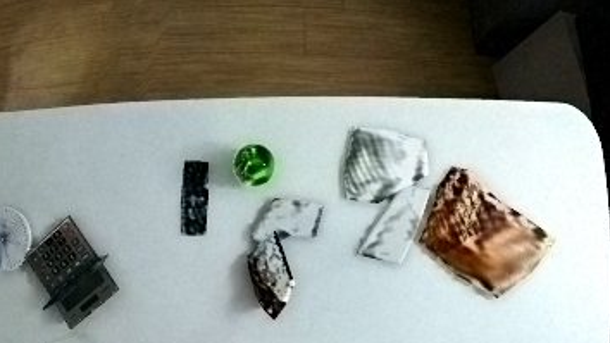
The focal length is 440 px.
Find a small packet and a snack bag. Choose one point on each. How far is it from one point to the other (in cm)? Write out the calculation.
Small packet: at (278, 278), depth ≈ 59.9 cm
Snack bag: at (474, 221), depth ≈ 63.2 cm
Difference in the image plane ≈ 31.7 cm
Depth difference = 63.2 - 59.9 = 3.3 cm
Distance = √(difference in the image plane² + depth difference²) = √(31.7² + 3.3²) = 31.9 cm
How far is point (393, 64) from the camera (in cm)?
145.6
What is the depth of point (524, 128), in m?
0.669
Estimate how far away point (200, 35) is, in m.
1.466
